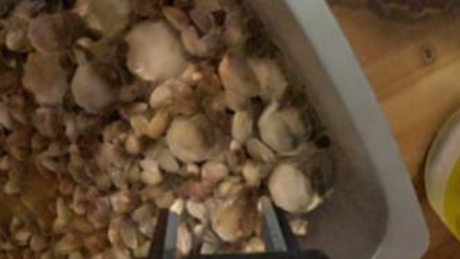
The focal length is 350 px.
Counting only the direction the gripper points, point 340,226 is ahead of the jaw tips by 0.088 metres.
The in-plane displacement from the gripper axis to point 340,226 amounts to 0.098 metres to the right and 0.073 metres down.
